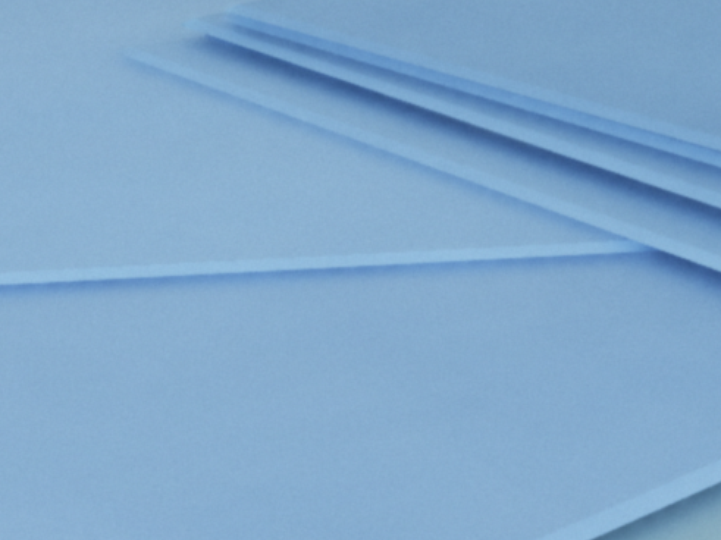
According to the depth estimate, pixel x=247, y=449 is 28.3 cm from the camera.
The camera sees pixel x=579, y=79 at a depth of 39.3 cm.
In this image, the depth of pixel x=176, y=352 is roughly 31.4 cm.
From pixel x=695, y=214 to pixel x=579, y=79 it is 4.8 cm.
